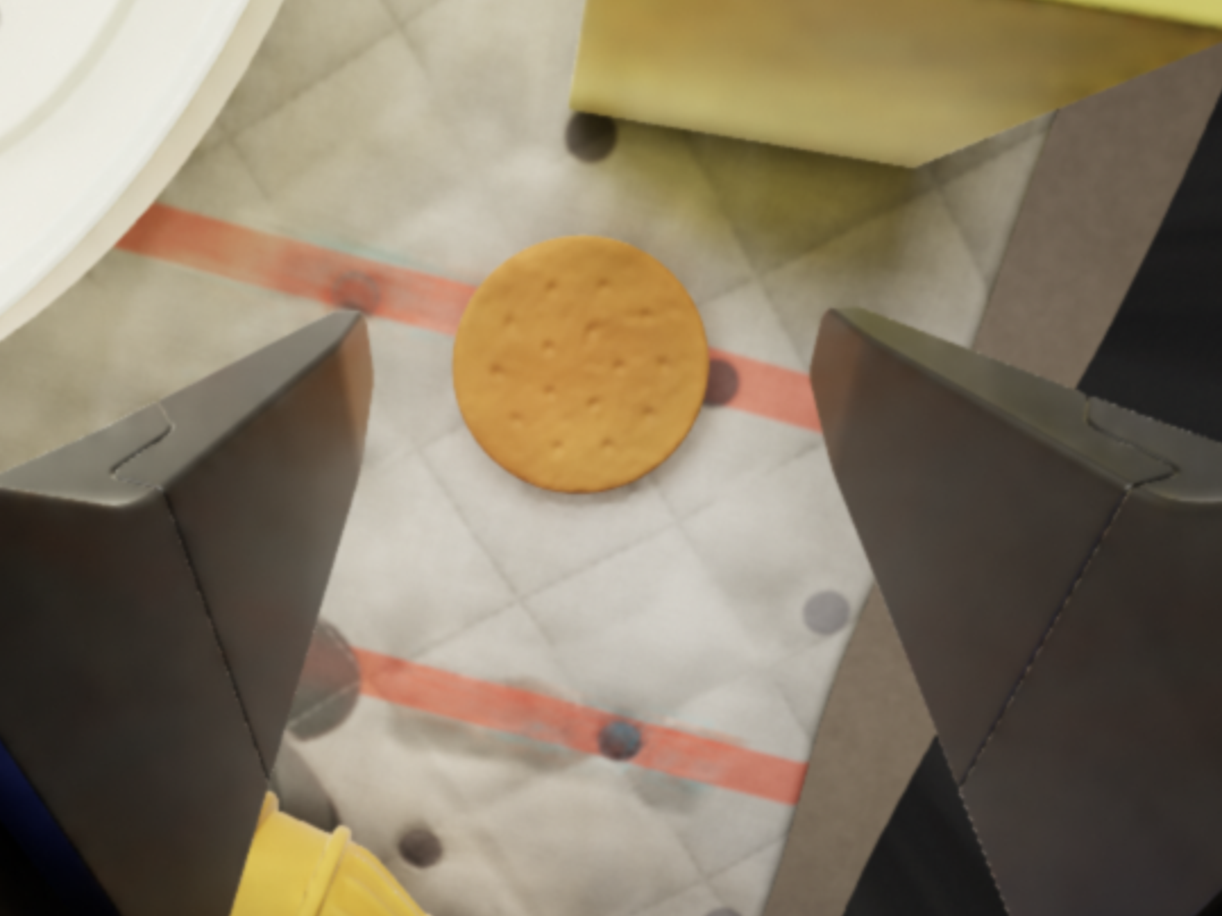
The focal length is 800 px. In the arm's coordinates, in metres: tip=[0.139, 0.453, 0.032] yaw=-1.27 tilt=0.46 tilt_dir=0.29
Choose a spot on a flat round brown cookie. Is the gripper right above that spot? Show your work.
Flat round brown cookie: pixel (572, 384)
Going straight down, the gripper lands at: (578, 343)
Gap right in the picture ~ -0.001 m
Gap up in the picture ~ -0.007 m
Picture right, in the arm's axes = (cos(yaw), sin(yaw)) = (cos(-1.27), sin(-1.27)) = (0.296, -0.955)
Picture up, in the arm's axes = (-sin(yaw), cos(yaw)) = (0.955, 0.296)
Move = gap right * picture right + gap up * picture up = -0.001 * (0.296, -0.955) + (-0.007) * (0.955, 0.296) = (-0.007, -0.001) m
Target = tip + move = (0.139, 0.453) + (-0.007, -0.001) = (0.132, 0.452) m
Length of the move = sqrt((-0.007)**2 + (-0.001)**2) = 0.007 m
Lined up (within 0.02 m)? 0.007 < 0.02, so yes
